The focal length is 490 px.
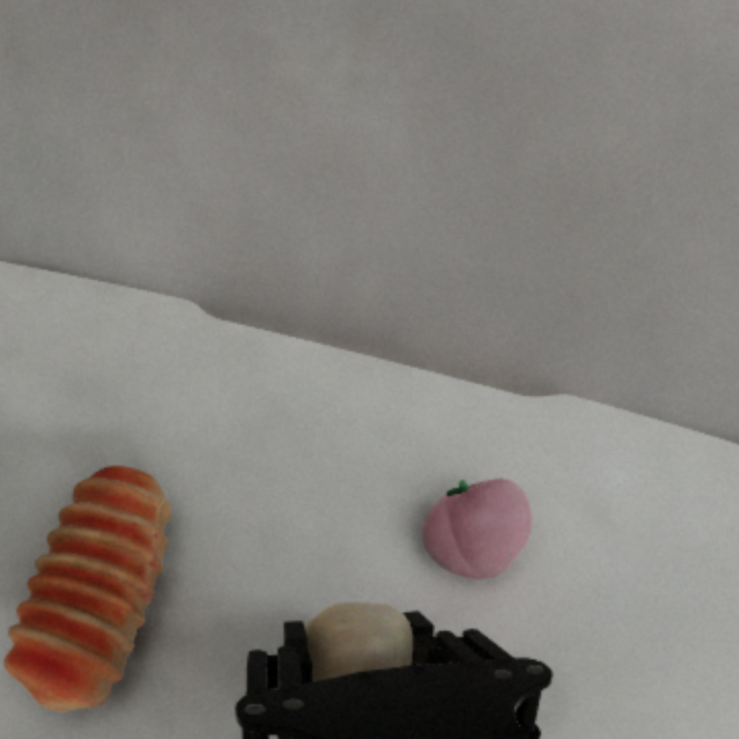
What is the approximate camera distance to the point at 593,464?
0.372 m

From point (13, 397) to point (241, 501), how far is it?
227mm

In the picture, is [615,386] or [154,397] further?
[615,386]

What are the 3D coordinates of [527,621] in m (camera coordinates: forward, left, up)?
(0.252, -0.099, -0.144)

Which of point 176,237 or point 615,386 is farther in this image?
point 176,237

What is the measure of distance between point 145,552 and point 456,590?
17.5cm

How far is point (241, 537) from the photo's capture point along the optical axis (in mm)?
272

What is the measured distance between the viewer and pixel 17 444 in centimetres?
29.1

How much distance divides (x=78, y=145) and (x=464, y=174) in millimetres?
403

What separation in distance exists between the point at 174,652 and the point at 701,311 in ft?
1.544

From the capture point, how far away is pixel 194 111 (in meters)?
0.384

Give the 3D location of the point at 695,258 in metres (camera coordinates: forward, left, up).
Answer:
(0.351, -0.284, 0.090)

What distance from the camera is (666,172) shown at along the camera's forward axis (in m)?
0.324

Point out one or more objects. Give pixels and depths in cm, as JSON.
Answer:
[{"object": "pink toy peach", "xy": [474, 519], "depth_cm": 25.8}, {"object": "orange brown striped bread", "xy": [90, 631], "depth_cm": 16.7}]

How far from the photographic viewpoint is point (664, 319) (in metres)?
0.386

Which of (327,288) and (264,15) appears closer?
(264,15)

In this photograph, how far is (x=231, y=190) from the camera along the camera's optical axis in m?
0.422

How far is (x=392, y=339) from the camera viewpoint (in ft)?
1.533
